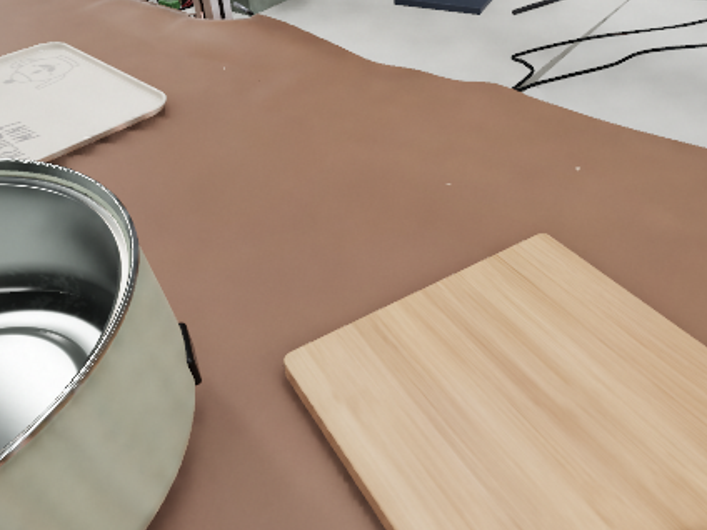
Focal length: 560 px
(1) When you look at this picture and think about how far things are from the camera, which would you say is nearer, the spot at pixel (162,389) or the wooden cutting board located at (574,397)? Tell me briefly.
Solution: The spot at pixel (162,389) is closer.
(2) Tell me how far into the scene the spot at pixel (627,55) sits, measured from the camera. No need to be exact. Tell me briefly.
Solution: I'd estimate 77 cm.
(3) From the camera's point of view, is the spot at pixel (552,57) or the spot at pixel (39,320) farther away? Tell me briefly.
Solution: I think the spot at pixel (552,57).
(4) Camera-to-spot at pixel (432,465) range? No need to be exact. Tell me briefly.
Solution: It's about 31 cm away.
(5) I want to know how far the spot at pixel (162,389) is from the wooden cutting board located at (574,397). No need to be exact. Tell me briefly.
Solution: Approximately 24 cm.
(6) If you stretched a string from the spot at pixel (49,237) straight to the spot at pixel (652,414), how long would it be? No need to be exact. Tell me briefly.
Solution: roughly 38 cm
(7) What is the depth value of the spot at pixel (49,237)? No need to be exact. Tell me briefly.
Solution: Approximately 34 cm.
